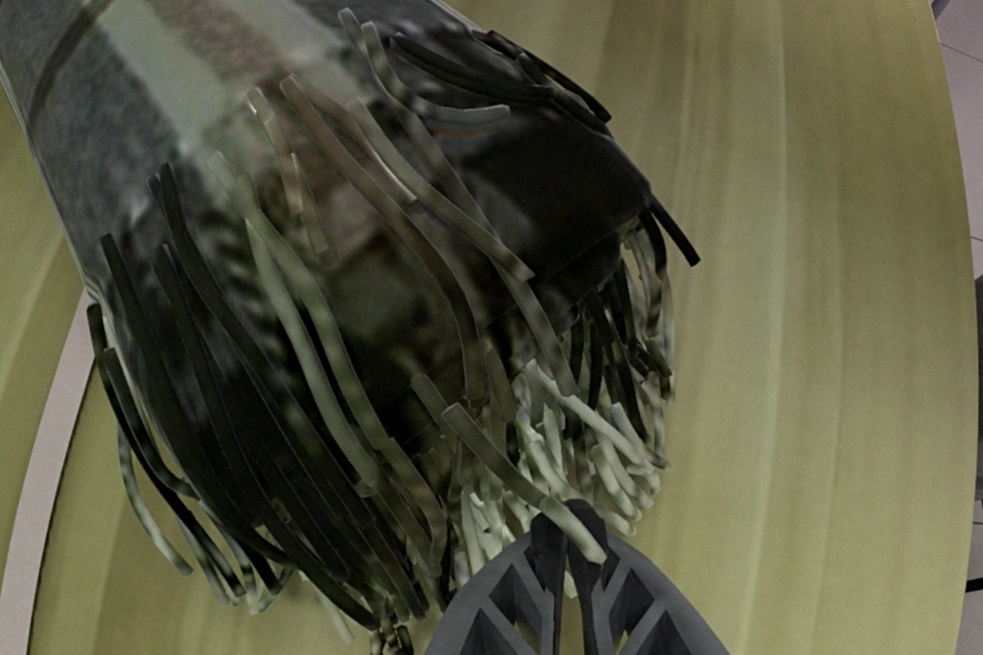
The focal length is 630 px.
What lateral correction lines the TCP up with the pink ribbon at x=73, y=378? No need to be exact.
8 in to the left
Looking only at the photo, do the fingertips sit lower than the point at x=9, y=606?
no
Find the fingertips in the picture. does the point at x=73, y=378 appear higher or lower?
higher
